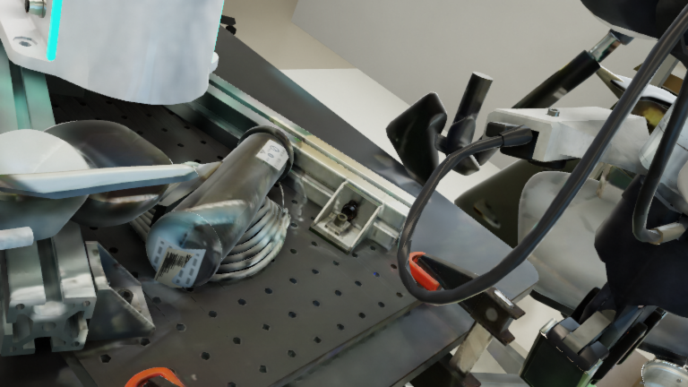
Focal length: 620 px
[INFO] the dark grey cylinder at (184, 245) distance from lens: 0.388 meters
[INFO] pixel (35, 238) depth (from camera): 0.331 meters
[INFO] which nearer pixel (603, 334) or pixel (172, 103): Pixel (603, 334)
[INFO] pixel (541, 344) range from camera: 0.335 meters
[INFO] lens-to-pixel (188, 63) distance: 0.501 meters
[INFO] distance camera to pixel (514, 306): 0.482 meters
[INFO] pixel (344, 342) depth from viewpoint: 0.426 meters
